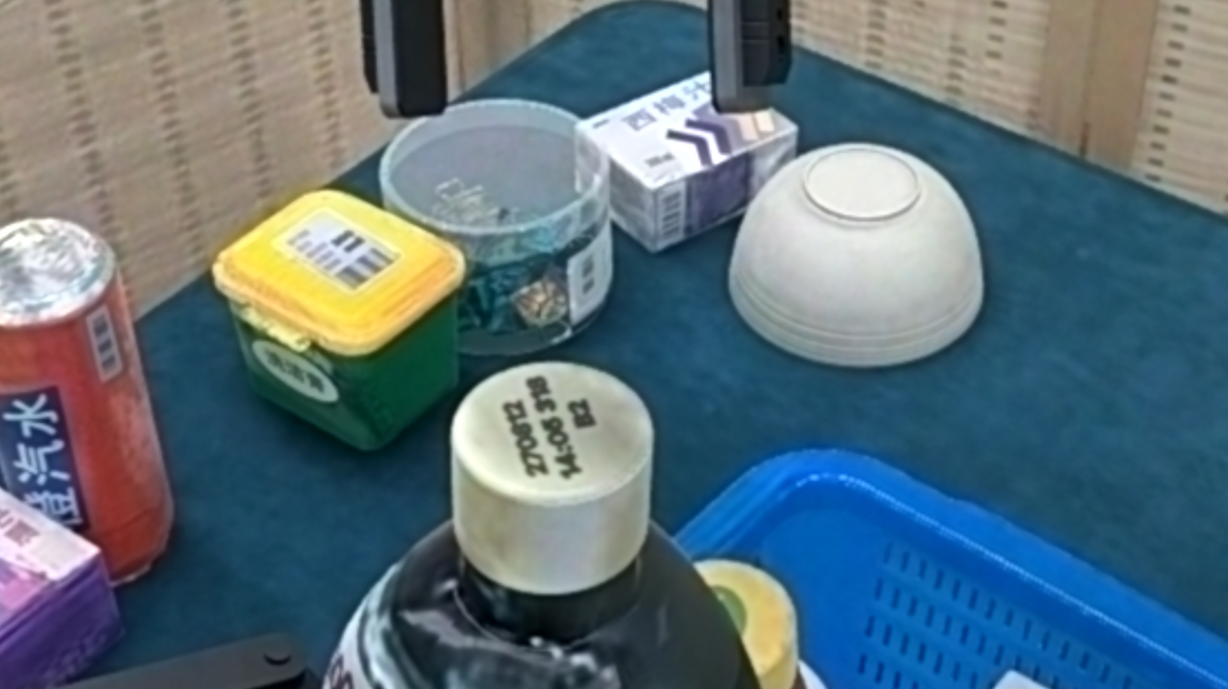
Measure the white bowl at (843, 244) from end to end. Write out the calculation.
Actual size ≈ 11.1 cm
Edge pixels: (733, 255), (979, 255)
Apparent size = 979 − 733 = 246 px
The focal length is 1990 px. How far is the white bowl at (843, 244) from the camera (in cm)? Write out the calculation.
Distance from the camera = focal length × actual size / apparent size = 1990 × 11.1 / 246 = 89.8 cm
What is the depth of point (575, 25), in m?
1.10
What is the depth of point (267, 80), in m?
1.51
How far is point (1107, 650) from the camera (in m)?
0.64
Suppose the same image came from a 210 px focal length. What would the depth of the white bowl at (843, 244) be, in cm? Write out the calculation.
Distance from the camera = focal length × actual size / apparent size = 210 × 11.1 / 246 = 9.5 cm
